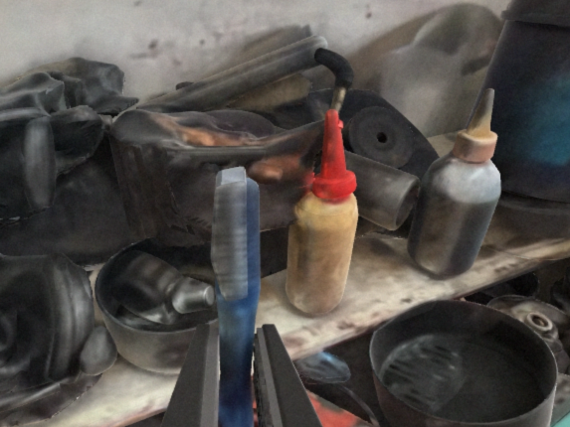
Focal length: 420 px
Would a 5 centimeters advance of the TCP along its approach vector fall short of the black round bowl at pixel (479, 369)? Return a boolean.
True

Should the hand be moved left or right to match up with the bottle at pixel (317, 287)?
Right.

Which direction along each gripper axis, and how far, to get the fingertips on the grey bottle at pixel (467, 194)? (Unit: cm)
Right: 14.5 centimeters / up: 4.4 centimeters / forward: 12.7 centimeters.

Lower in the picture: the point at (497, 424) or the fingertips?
The point at (497, 424).

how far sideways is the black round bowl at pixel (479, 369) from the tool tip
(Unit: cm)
Right: 16.1 centimeters.

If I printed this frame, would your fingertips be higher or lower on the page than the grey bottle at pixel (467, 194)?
Lower.

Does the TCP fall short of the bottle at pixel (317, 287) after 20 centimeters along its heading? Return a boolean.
False

